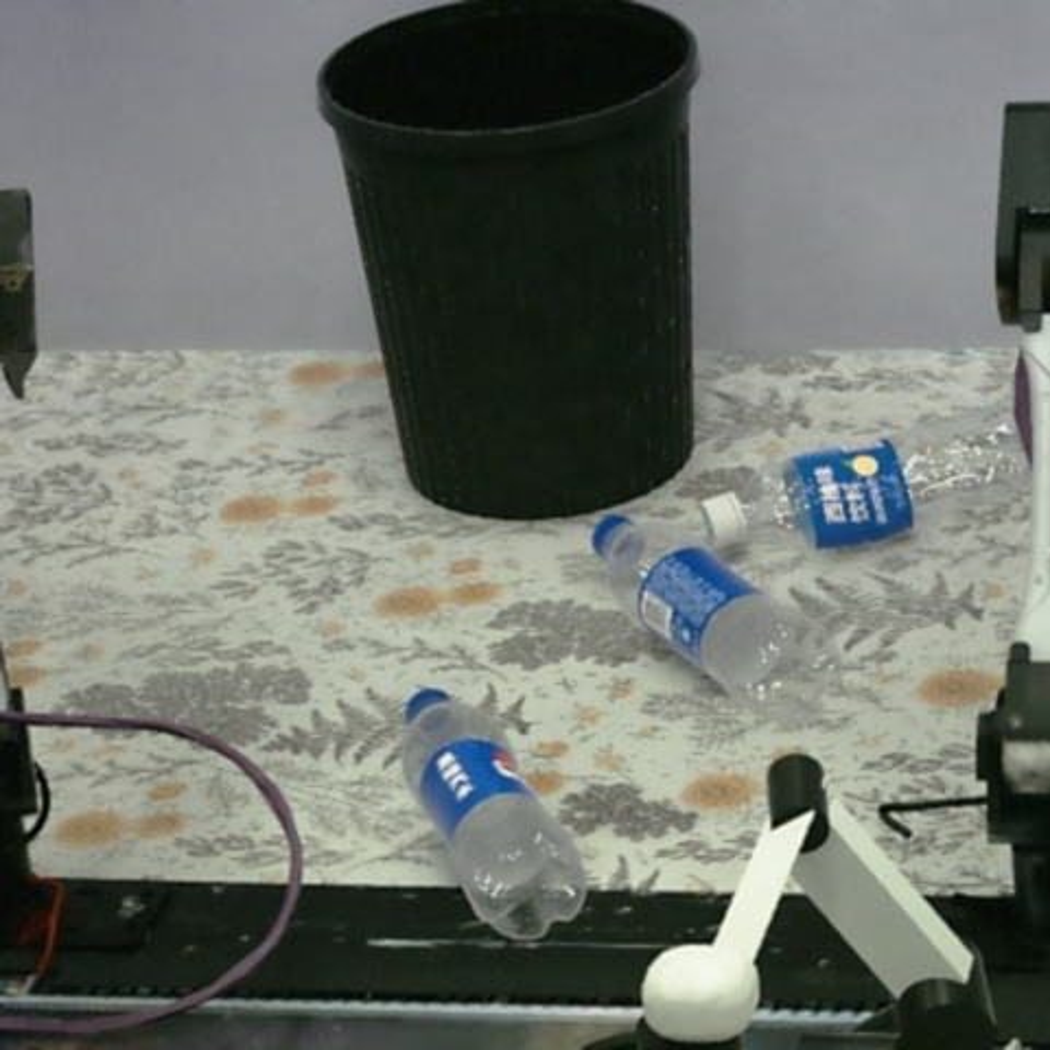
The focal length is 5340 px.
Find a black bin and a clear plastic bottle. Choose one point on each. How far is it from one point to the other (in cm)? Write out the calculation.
Black bin: at (587, 208), depth ≈ 325.8 cm
Clear plastic bottle: at (764, 679), depth ≈ 306.9 cm
Difference in the image plane ≈ 30.2 cm
Depth difference = 325.8 − 306.9 = 18.9 cm
Total distance = √(difference in the image plane² + depth difference²) = √(30.2² + 18.9²) = 35.6 cm
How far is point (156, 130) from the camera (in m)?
3.619
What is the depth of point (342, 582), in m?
3.303
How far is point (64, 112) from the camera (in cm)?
362.3
